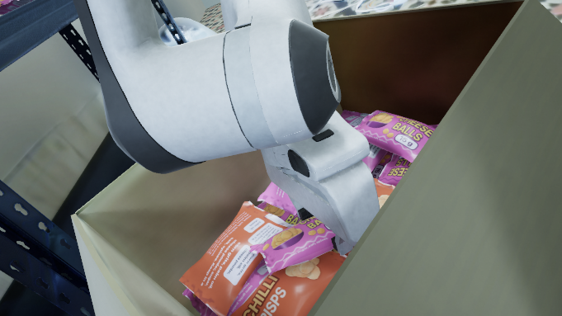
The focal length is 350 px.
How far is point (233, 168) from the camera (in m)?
0.516
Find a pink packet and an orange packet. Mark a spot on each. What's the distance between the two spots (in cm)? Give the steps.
Pink packet: pixel (310, 236), depth ≈ 40.8 cm
Orange packet: pixel (214, 290), depth ≈ 42.9 cm
Offset across the image ≈ 13.7 cm
Depth offset = 42.9 - 40.8 = 2.1 cm
Total distance = sqrt(offset across the image^2 + depth offset^2) = sqrt(13.7^2 + 2.1^2) = 13.9 cm
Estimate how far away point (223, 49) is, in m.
0.240
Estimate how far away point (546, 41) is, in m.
0.327
